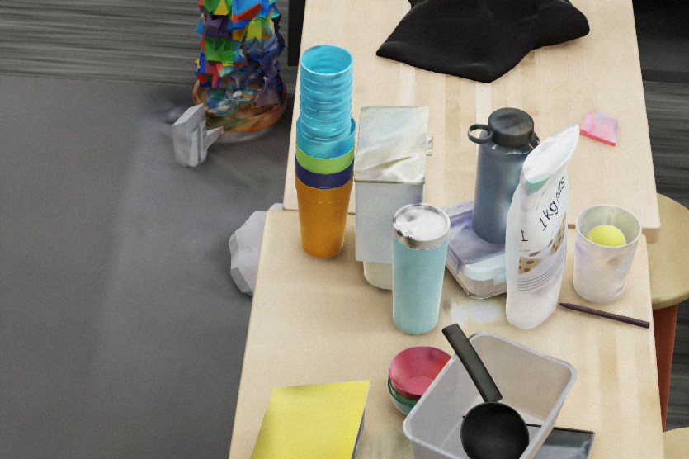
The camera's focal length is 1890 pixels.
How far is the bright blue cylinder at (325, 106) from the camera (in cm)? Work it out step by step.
Actual size ≈ 14.2 cm
Opposite edges: (325, 142), (326, 44)
Size in the image = √((326 − 325)² + (142 − 44)²) = 98 px
Distance = focal length × actual size ÷ size in the image = 1890 × 14.2 ÷ 98 = 273.9 cm
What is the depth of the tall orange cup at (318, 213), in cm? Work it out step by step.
Actual size ≈ 7.3 cm
Opposite edges: (298, 213), (347, 214)
Size in the image = √((347 − 298)² + (214 − 213)²) = 49 px
Distance = focal length × actual size ÷ size in the image = 1890 × 7.3 ÷ 49 = 281.6 cm
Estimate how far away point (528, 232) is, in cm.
266.1
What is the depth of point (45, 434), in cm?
393.3
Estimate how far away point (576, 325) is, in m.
2.814
